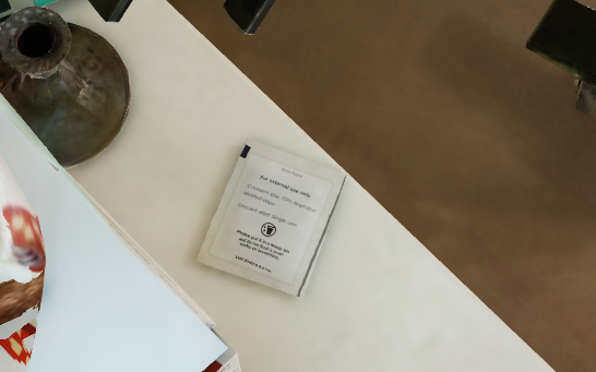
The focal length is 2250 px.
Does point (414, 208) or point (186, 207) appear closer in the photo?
point (186, 207)

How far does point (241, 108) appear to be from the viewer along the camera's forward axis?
135.3cm

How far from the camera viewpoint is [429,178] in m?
2.46

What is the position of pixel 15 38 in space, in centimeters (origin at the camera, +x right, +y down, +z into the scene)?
(-15.9, -8.3, 127.1)

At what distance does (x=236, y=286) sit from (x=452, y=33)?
4.056 feet

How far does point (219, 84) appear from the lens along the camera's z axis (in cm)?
135.8

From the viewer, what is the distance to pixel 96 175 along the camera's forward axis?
133.9 centimetres

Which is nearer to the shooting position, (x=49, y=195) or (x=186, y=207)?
(x=49, y=195)

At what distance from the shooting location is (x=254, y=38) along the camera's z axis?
8.235 feet

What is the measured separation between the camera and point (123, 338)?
1181 mm

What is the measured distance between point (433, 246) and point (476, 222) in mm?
54

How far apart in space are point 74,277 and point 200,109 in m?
0.20

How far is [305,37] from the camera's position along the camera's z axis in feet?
8.24

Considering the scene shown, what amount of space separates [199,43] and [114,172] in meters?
0.10

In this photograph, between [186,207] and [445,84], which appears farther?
[445,84]

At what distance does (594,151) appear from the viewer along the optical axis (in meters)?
2.47

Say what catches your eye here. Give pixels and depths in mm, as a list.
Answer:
- white wipe packet (255,214): 1326 mm

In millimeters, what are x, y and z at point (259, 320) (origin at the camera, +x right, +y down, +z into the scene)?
(-23, 78, 1311)
